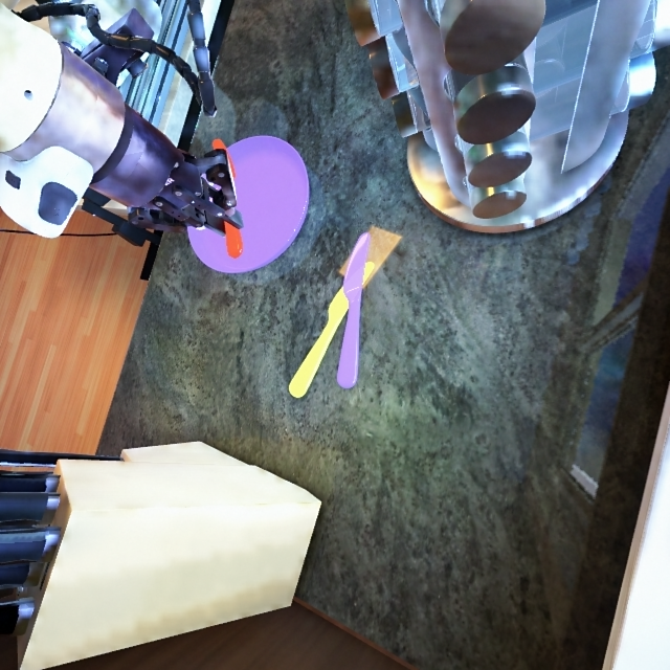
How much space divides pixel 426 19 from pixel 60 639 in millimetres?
437

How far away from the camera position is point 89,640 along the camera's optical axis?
0.278 metres

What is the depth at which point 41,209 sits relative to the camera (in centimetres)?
28.9

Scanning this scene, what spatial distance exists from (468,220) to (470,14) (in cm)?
23.0

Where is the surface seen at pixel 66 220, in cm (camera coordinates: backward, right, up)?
(-30.6, -20.8, 8.9)

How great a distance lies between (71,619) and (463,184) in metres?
0.445

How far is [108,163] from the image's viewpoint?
309mm

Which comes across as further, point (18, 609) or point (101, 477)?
point (101, 477)

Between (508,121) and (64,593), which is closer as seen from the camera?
(508,121)

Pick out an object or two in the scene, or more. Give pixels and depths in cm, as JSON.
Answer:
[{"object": "orange plastic knife", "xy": [233, 238], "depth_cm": 47.1}, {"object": "wooden knife block", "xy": [220, 526], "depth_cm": 33.2}, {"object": "yellow plastic knife", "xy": [327, 335], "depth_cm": 44.3}]

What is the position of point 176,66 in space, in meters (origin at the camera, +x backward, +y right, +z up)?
(-0.298, -0.119, 0.202)

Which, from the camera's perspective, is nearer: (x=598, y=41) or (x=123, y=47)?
(x=598, y=41)

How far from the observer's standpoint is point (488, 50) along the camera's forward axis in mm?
185

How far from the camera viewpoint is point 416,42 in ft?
0.742

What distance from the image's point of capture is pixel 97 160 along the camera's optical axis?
296mm

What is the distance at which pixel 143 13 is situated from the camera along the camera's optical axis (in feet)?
2.136

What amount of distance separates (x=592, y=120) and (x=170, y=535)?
1.476 ft

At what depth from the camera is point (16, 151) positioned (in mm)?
271
